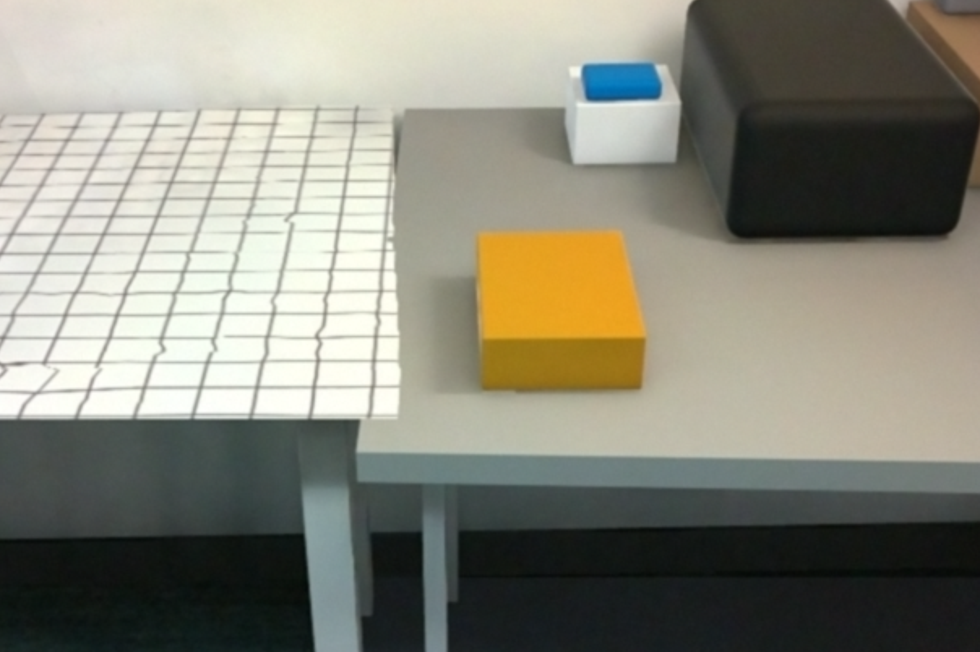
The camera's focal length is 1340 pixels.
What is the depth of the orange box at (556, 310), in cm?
109.7
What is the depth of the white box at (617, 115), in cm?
150.6
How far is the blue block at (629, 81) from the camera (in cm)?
137.3
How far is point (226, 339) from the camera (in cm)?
118.0
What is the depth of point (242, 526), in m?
1.981
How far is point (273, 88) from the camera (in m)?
1.607
